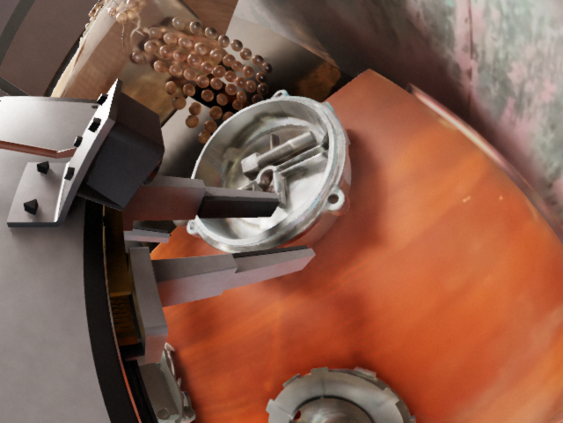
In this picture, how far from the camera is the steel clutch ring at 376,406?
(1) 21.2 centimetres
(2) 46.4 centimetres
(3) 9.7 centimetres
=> (3) 9.7 centimetres
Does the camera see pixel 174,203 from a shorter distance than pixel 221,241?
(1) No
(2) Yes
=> (2) Yes
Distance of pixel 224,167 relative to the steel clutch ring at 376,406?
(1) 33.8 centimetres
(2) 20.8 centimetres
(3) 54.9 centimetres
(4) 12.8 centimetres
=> (2) 20.8 centimetres
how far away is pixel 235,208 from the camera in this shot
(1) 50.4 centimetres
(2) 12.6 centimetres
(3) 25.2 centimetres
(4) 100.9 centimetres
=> (2) 12.6 centimetres
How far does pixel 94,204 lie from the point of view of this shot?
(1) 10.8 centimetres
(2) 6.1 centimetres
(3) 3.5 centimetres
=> (2) 6.1 centimetres
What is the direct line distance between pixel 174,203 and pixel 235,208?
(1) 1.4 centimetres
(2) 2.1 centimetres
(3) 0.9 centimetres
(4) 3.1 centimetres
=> (4) 3.1 centimetres
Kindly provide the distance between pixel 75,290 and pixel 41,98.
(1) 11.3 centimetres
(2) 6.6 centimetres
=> (1) 11.3 centimetres
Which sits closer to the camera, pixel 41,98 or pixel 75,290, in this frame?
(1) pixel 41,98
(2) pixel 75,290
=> (2) pixel 75,290
